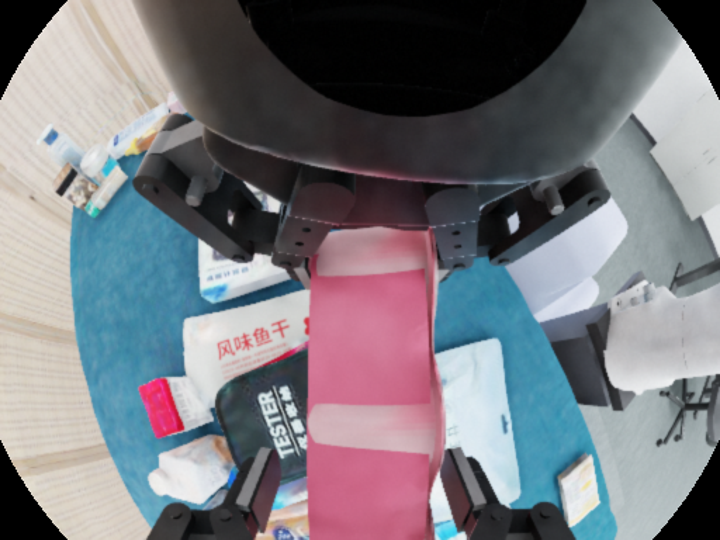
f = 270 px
Input: Current distance from fingertips to the red-lidded white box at (170, 404) (centimeters)?
Output: approx. 24.0 cm
Input: How far off is the spot at (235, 409) from whoever took this picture (centimeters)?
Output: approx. 22.9 cm
Input: How far forward must the end effector still travel before its fingertips draw even with the spot at (211, 367) (centimeters)?
Output: approx. 17.8 cm
Input: how far the spot at (485, 338) from gripper fingers
Report lengths in centimeters.
Output: approx. 26.3 cm
Input: Lateral offset, tool tip to the spot at (211, 367) (centimeters)?
Output: left 18.4 cm
Input: Lateral offset direction of the spot at (235, 409) relative to the TCP: left or right?
Output: left
